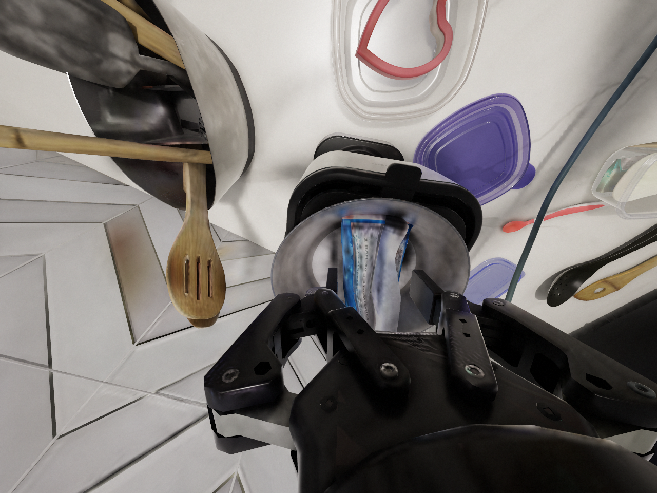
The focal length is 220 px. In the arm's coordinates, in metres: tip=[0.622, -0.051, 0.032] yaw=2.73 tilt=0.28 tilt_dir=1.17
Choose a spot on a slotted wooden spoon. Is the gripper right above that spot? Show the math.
Slotted wooden spoon: at (196, 230)
Spot straight below the gripper: (372, 275)
Error right in the image ≈ -0.182 m
Error up in the image ≈ -0.005 m (as if seen from straight overhead; perspective puts the point's pixel above the landing spot)
Image right, in the arm's axes = (cos(yaw), sin(yaw)) = (cos(2.73), sin(2.73)) = (-0.916, 0.400)
Image up, in the arm's axes = (-sin(yaw), cos(yaw)) = (-0.400, -0.916)
Move = error right * image right + error up * image up = -0.182 * (-0.916, 0.400) + (-0.005) * (-0.400, -0.916) = (0.169, -0.068) m
New position = tip + move = (0.622, -0.051) + (0.169, -0.068) = (0.791, -0.119) m
Length of the move = sqrt(0.169^2 + (-0.068)^2) = 0.182 m
Lined up (within 0.02 m)? 0.182 >= 0.02, so no
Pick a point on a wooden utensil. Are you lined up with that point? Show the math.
Wooden utensil: at (54, 139)
Spot straight below the gripper: (372, 275)
Error right in the image ≈ -0.282 m
Error up in the image ≈ 0.085 m
Image right, in the arm's axes = (cos(yaw), sin(yaw)) = (cos(2.73), sin(2.73)) = (-0.916, 0.400)
Image up, in the arm's axes = (-sin(yaw), cos(yaw)) = (-0.400, -0.916)
Move = error right * image right + error up * image up = -0.282 * (-0.916, 0.400) + 0.085 * (-0.400, -0.916) = (0.224, -0.191) m
New position = tip + move = (0.622, -0.051) + (0.224, -0.191) = (0.846, -0.242) m
Length of the move = sqrt(0.224^2 + (-0.191)^2) = 0.294 m
Lined up (within 0.02 m)? 0.294 >= 0.02, so no
